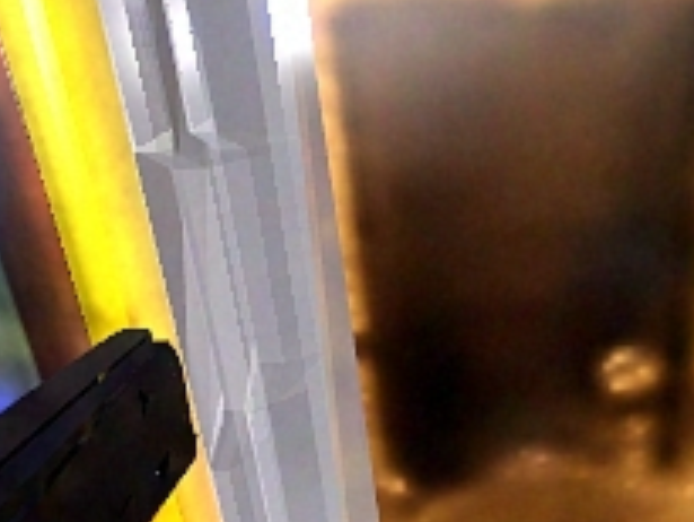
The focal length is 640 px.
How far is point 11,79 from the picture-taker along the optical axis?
0.097 meters

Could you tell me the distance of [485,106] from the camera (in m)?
0.082

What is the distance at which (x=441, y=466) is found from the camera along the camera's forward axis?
0.100 meters

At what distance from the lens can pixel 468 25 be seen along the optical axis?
0.079 metres

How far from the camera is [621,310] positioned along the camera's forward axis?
85mm

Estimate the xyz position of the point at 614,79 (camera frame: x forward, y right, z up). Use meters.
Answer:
(0.077, 0.036, 0.022)

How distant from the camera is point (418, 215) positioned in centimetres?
8.8

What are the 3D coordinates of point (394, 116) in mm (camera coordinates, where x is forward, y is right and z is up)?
(85, 9, 18)

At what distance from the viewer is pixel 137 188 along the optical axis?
0.111 m

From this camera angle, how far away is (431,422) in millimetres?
98

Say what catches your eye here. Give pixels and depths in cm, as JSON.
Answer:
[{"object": "brown rectangular panel", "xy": [577, 110], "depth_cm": 7.9}]
